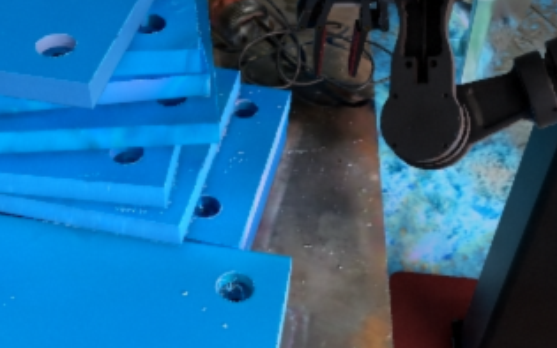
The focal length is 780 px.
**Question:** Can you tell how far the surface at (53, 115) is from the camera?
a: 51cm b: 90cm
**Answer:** b

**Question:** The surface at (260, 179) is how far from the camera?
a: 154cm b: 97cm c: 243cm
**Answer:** b

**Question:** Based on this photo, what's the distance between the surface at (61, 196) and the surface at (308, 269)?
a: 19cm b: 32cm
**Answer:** b

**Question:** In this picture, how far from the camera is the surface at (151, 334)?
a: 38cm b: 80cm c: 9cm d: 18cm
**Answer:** b

